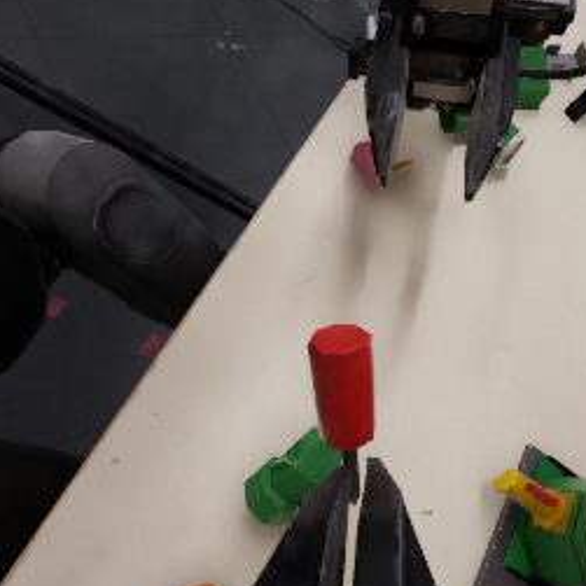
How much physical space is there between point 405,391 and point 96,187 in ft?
0.871

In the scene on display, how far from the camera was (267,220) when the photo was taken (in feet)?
0.839

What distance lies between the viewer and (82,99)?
49.99 inches

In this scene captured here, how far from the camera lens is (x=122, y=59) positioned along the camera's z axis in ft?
4.422

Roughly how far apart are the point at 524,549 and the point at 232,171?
119.5cm

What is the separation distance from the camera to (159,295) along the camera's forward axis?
14.43 inches

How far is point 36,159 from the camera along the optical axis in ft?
1.073

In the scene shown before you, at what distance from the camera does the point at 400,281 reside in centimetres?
24.8

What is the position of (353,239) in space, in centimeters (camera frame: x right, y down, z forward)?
(5.1, -3.0, 25.8)

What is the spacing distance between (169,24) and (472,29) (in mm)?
1471

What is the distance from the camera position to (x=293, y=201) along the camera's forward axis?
264 mm

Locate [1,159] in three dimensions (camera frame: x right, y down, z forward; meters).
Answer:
(-0.173, -0.075, 0.332)

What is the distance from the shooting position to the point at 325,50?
1.518 meters

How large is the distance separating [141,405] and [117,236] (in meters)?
0.172
